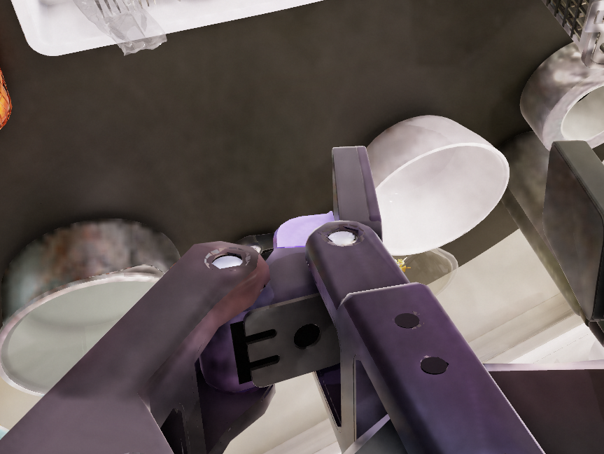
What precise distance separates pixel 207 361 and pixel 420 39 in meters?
0.640

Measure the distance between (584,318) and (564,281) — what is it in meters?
0.040

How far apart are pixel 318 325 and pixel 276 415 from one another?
3.448 feet

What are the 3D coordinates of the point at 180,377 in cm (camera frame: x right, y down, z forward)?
(-1.6, 2.0, 10.3)

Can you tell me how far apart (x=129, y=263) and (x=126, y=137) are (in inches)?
4.50

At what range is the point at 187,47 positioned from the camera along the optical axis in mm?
646

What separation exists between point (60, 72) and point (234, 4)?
154 mm

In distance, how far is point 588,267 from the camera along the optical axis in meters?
0.142

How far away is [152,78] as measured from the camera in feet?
2.158

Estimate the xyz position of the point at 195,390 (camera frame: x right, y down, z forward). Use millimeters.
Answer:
(-14, 22, 108)

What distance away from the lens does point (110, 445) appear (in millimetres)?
86

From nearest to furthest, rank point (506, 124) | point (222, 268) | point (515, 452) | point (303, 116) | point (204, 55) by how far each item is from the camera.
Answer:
point (515, 452) → point (222, 268) → point (204, 55) → point (303, 116) → point (506, 124)

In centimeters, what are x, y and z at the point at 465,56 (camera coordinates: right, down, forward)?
(15.8, -16.4, 75.8)

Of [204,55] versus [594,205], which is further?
[204,55]

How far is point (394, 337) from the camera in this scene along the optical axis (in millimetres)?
95

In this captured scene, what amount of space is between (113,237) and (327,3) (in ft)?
0.950

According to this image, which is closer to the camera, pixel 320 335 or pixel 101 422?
pixel 101 422

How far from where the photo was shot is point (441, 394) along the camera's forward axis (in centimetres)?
8.5

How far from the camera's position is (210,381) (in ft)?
0.417

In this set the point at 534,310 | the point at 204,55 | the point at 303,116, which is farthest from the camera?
the point at 534,310

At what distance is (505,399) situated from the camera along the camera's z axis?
8.5cm

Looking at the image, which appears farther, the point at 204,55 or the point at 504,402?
the point at 204,55

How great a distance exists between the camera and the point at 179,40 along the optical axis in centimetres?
63.7
